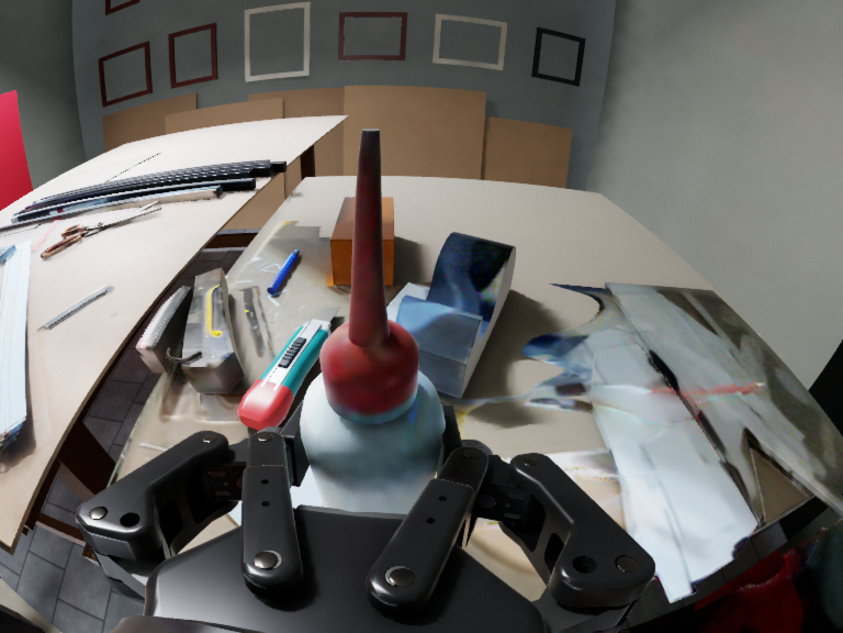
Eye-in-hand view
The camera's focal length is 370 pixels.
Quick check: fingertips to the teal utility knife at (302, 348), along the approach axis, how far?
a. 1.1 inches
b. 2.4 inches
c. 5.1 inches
c

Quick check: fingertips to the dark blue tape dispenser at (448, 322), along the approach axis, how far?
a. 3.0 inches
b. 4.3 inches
b

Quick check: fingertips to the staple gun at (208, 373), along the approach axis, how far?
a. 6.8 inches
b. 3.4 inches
b

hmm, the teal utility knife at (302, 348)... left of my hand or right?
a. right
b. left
b

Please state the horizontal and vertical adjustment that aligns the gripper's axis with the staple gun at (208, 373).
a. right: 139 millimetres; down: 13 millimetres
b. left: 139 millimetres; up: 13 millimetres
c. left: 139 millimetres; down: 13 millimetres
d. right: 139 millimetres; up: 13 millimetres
c

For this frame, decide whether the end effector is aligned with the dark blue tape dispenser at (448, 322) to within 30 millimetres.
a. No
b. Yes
a

